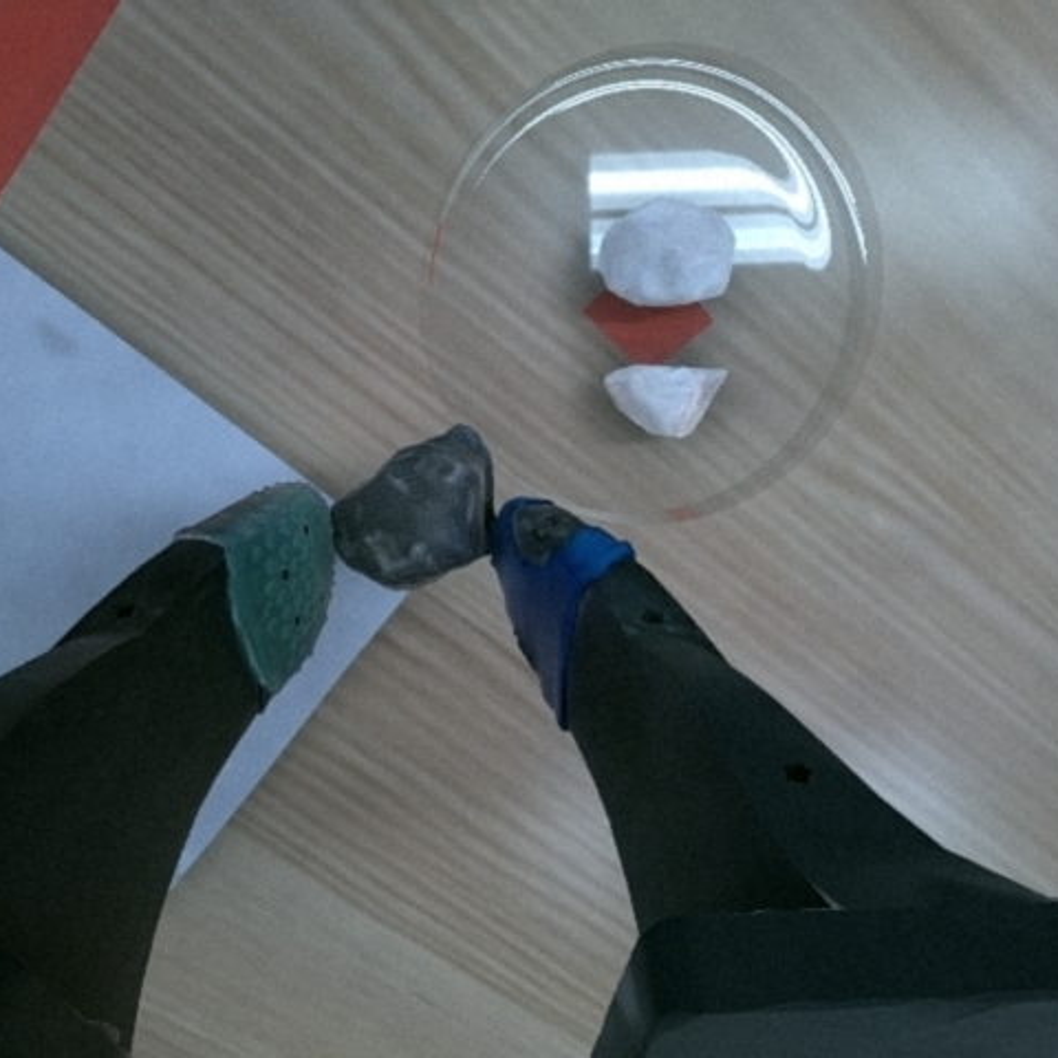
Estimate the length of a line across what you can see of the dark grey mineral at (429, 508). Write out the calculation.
Real span ≈ 2.9 cm
Opposite edges: (337, 552), (493, 479)
Span in pixels = √((493 − 337)² + (552 − 479)²) = 172 px
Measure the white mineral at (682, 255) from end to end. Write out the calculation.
Real span ≈ 2.6 cm
Opposite edges: (601, 242), (731, 263)
Span in pixels = √((731 − 601)² + (263 − 242)²) = 132 px
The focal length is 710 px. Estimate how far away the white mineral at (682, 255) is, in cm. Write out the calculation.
Distance = focal length × real span / span in pixels = 710 × 2.6 / 132 = 14.0 cm
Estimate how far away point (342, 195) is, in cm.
15.2
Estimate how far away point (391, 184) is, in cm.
15.2
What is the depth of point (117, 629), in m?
0.076
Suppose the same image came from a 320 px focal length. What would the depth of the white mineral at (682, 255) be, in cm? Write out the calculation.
Distance = focal length × real span / span in pixels = 320 × 2.6 / 132 = 6.3 cm
